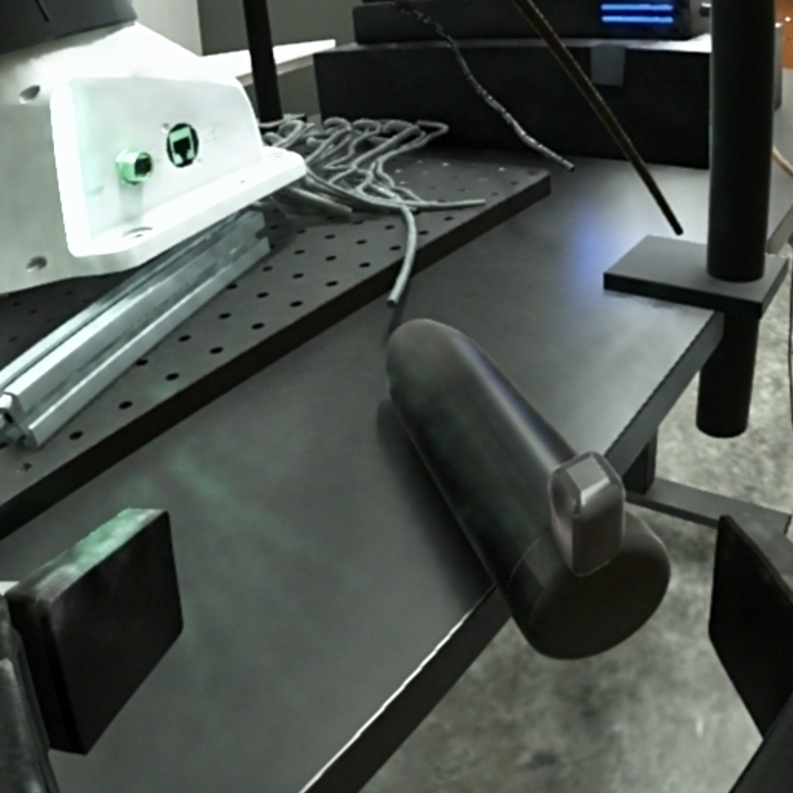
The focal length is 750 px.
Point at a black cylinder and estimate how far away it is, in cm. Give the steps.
Position in the image: (485, 457)
Endpoints: (456, 516), (572, 447)
Span in the image = sqrt((572 - 456)^2 + (516 - 447)^2) = 135 px
Actual span ≈ 3.7 cm
Distance from the camera = focal length * actual span / span in the image = 750 * 3.7 / 135 = 20.6 cm
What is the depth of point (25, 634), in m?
0.070
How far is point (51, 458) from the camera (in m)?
0.249
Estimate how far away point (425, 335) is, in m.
0.262
